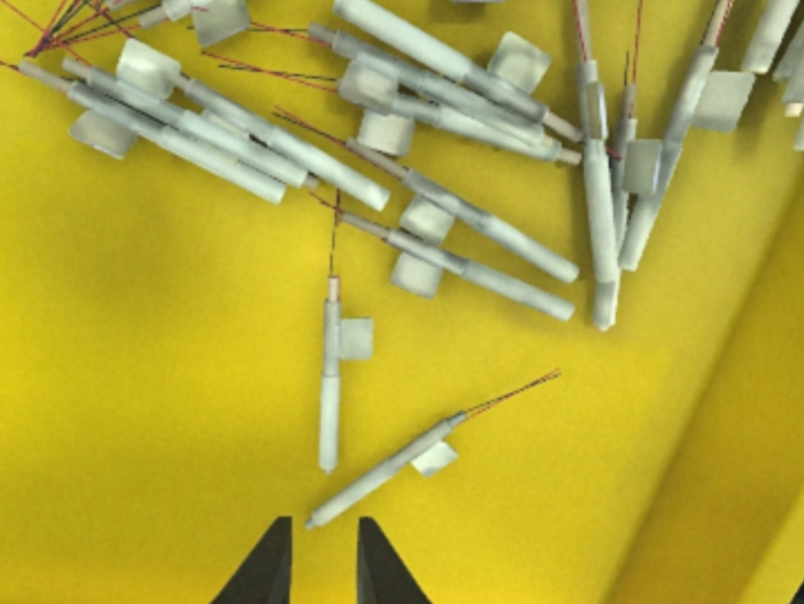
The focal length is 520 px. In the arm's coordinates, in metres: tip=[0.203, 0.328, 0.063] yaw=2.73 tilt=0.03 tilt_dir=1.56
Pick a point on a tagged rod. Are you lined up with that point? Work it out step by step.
Tagged rod: at (355, 344)
Spot straight below the gripper: (326, 446)
Offset right in the image ≈ 0.007 m
Offset up in the image ≈ 0.029 m
Image right, in the arm's axes = (cos(yaw), sin(yaw)) = (cos(2.73), sin(2.73)) = (-0.916, 0.400)
Image up, in the arm's axes = (-sin(yaw), cos(yaw)) = (-0.400, -0.916)
Move = offset right · image right + offset up · image up = 0.007 · (-0.916, 0.400) + 0.029 · (-0.400, -0.916) = (-0.018, -0.024) m
New position = tip + move = (0.203, 0.328) + (-0.018, -0.024) = (0.185, 0.304) m
Distance to move = √((-0.018)² + (-0.024)²) = 0.030 m
Lined up (within 0.02 m)? 0.030 ≥ 0.02, so no
